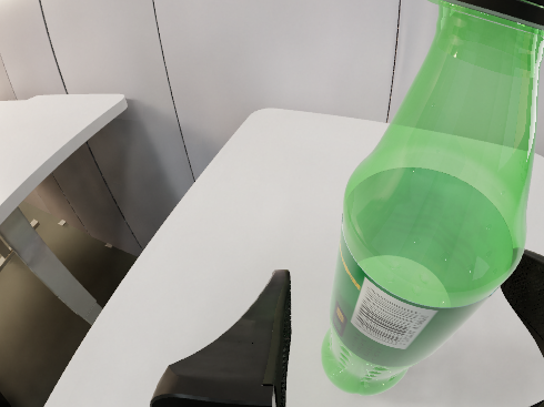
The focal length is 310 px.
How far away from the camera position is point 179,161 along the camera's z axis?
0.667 metres

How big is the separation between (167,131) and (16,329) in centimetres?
119.3

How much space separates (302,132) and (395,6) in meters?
0.222

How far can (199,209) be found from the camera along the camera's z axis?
0.331 metres

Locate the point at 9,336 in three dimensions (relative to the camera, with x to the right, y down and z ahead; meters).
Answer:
(-1.146, 0.606, 0.905)

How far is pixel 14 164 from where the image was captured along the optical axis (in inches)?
16.76

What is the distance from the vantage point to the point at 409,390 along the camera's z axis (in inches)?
7.05

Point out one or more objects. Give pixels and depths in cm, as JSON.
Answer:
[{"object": "green bottle", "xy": [462, 196], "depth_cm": 5.6}]

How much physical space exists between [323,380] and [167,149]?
590 millimetres

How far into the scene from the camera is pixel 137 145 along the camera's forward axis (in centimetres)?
69.1

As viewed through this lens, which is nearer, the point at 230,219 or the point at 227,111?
the point at 230,219

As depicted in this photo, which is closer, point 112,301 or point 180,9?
point 112,301

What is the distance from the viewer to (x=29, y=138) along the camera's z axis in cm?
49.5

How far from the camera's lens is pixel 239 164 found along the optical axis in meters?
0.383

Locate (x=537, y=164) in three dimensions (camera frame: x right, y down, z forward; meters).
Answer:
(0.403, -0.050, 0.338)

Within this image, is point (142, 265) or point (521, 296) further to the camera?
point (142, 265)

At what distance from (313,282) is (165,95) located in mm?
471

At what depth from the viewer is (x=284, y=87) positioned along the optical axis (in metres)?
0.456
